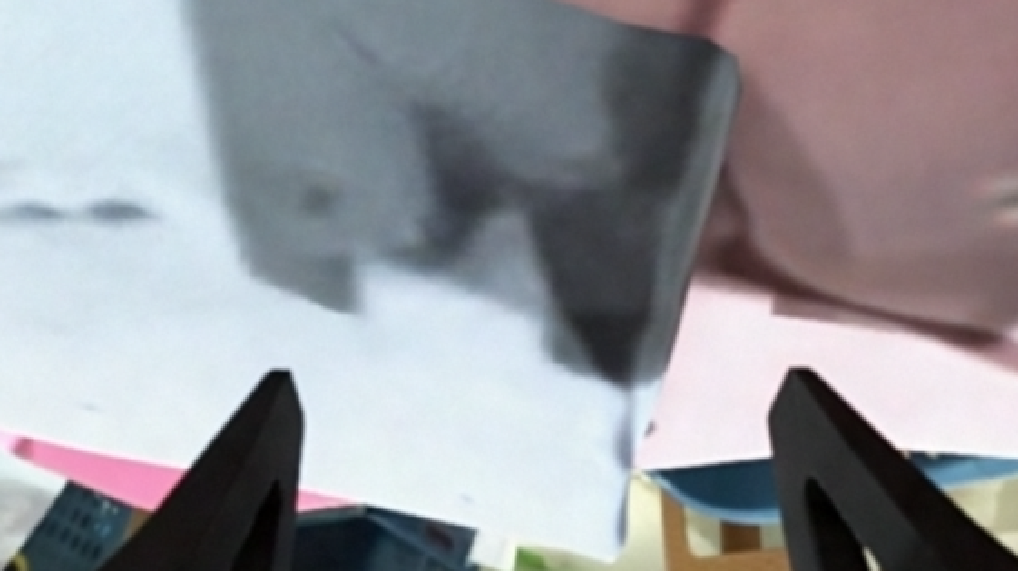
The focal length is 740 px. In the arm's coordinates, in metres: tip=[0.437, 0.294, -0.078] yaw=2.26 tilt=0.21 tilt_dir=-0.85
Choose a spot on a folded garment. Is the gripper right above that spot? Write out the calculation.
Folded garment: pixel (158, 153)
Where the gripper would land: (543, 360)
Offset right in the picture: about -0.061 m
Offset up in the picture: about 0.025 m
Picture right, in the arm's axes = (cos(yaw), sin(yaw)) = (cos(2.26), sin(2.26)) = (-0.636, 0.772)
Picture up, in the arm's axes = (-sin(yaw), cos(yaw)) = (-0.772, -0.636)
Move = offset right * picture right + offset up * picture up = -0.061 * (-0.636, 0.772) + 0.025 * (-0.772, -0.636) = (0.019, -0.063) m
Target = tip + move = (0.437, 0.294) + (0.019, -0.063) = (0.456, 0.231) m
Length of the move = sqrt(0.019^2 + (-0.063)^2) = 0.066 m
Lined up (within 0.02 m)? 0.066 >= 0.02, so no
